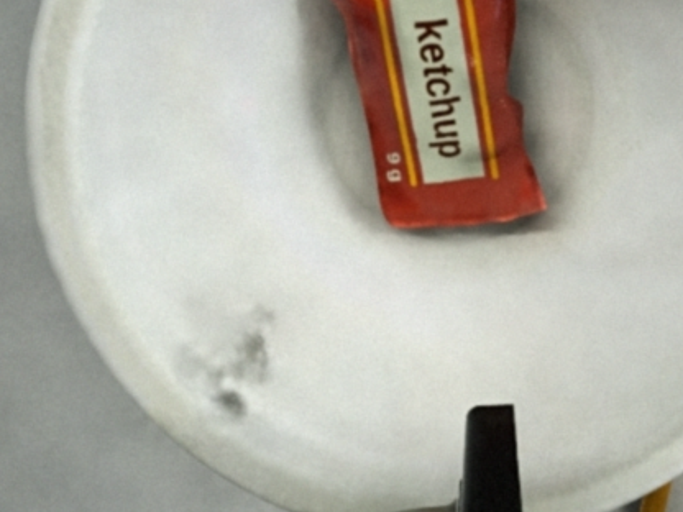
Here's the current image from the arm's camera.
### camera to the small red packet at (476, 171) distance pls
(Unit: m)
0.251 m

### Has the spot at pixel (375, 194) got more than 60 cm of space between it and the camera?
no

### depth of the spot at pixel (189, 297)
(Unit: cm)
22.9 cm

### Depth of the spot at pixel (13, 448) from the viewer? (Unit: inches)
11.8 in

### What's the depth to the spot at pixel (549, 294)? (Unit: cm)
25.2 cm

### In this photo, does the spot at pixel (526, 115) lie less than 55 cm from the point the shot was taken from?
yes

